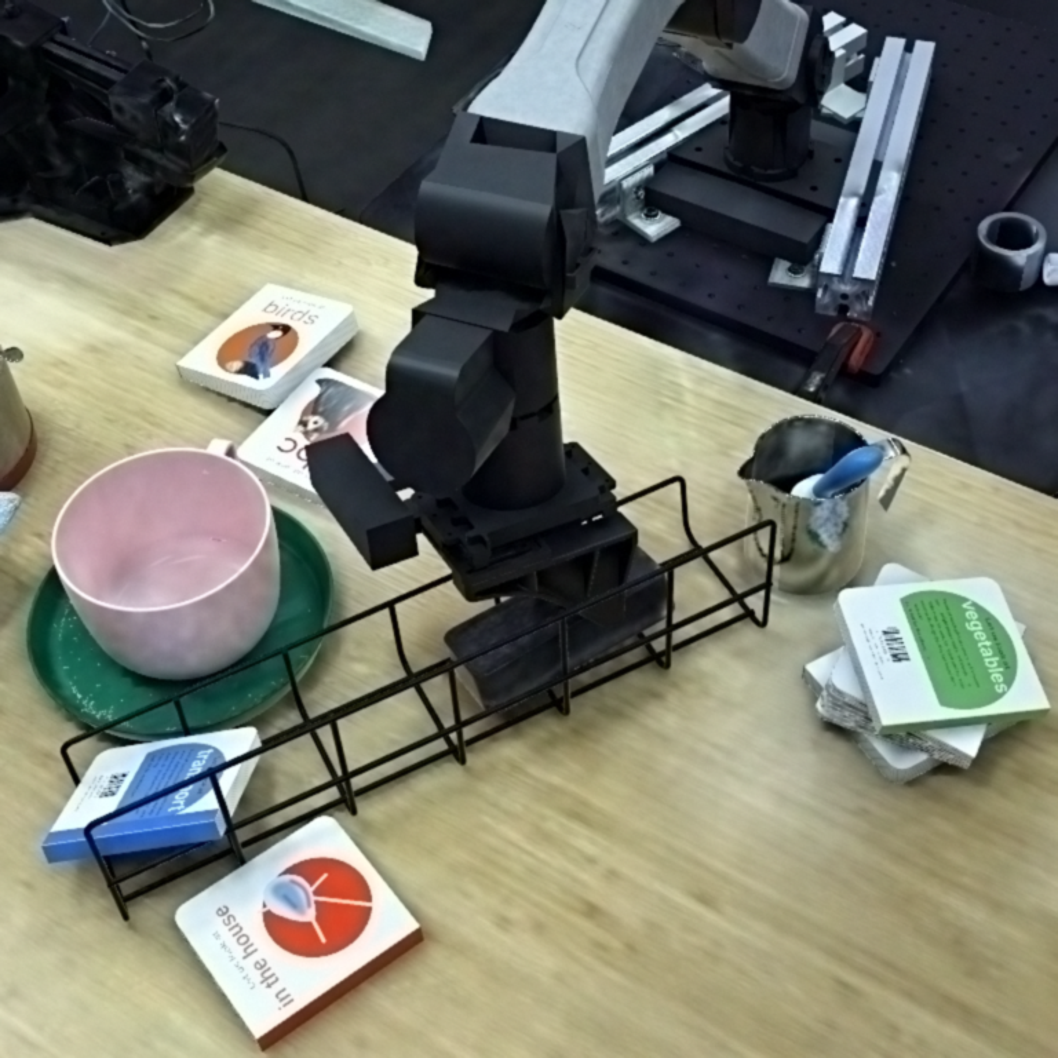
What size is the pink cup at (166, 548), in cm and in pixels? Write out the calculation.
Real span ≈ 14.1 cm
Edges: (135, 454), (209, 674)
Span in pixels = √((209 − 135)² + (674 − 454)²) = 232 px
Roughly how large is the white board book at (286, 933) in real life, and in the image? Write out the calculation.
Real span ≈ 10.0 cm
Edges: (214, 983), (376, 872)
Span in pixels = √((376 − 214)² + (983 − 872)²) = 196 px
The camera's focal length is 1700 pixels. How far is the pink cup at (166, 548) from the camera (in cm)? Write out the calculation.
Distance from the camera = focal length × real span / span in pixels = 1700 × 14.1 / 232 = 103.3 cm
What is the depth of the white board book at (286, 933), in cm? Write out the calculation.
Distance from the camera = focal length × real span / span in pixels = 1700 × 10.0 / 196 = 86.7 cm
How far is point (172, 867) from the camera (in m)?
0.932
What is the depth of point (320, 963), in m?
0.874
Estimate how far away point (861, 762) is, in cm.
95.2
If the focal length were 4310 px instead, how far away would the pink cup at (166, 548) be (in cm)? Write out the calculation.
Distance from the camera = focal length × real span / span in pixels = 4310 × 14.1 / 232 = 261.9 cm
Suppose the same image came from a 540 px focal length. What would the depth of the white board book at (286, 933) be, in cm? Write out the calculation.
Distance from the camera = focal length × real span / span in pixels = 540 × 10.0 / 196 = 27.6 cm
